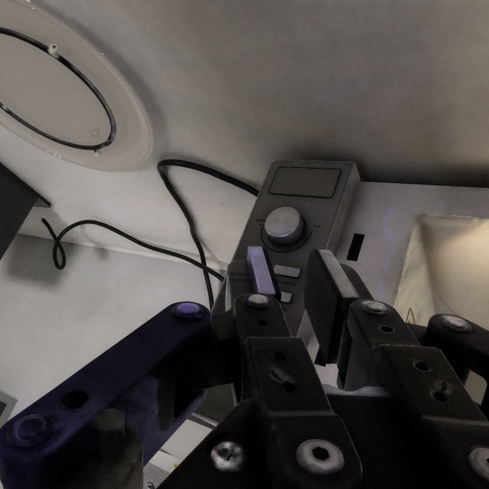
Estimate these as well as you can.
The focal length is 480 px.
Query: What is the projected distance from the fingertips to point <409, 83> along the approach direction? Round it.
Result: About 0.20 m.
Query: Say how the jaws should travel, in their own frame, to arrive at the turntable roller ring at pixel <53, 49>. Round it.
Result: Move 0.17 m left, 0.07 m up and 0.31 m forward.
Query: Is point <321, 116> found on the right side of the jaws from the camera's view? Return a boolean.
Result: True
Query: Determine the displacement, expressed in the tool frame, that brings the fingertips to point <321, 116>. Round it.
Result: Measured from the fingertips in the gripper's own frame, point <321, 116> lies 0.07 m right, 0.02 m up and 0.25 m forward.
